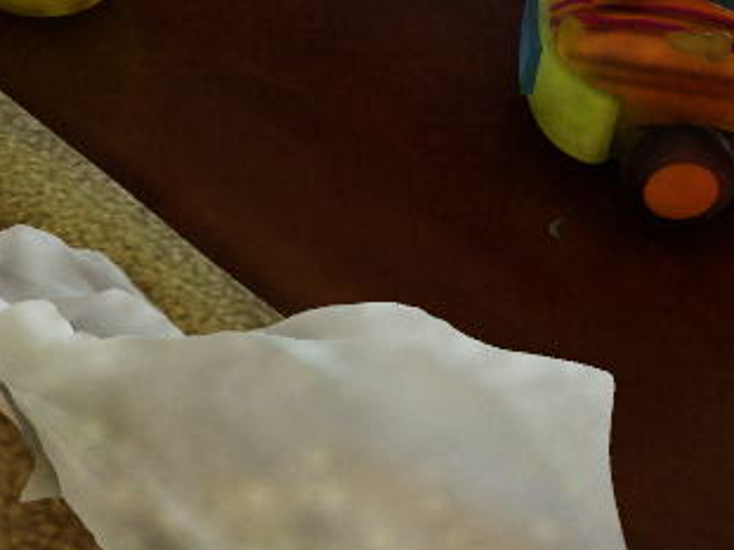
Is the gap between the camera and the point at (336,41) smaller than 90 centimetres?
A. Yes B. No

A.

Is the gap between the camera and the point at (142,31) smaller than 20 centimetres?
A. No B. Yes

A.

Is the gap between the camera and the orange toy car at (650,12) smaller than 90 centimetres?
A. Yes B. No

A.

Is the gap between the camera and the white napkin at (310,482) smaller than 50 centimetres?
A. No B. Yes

B.

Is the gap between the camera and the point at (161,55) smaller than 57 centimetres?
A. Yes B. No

A.

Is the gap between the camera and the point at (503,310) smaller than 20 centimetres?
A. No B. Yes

A.

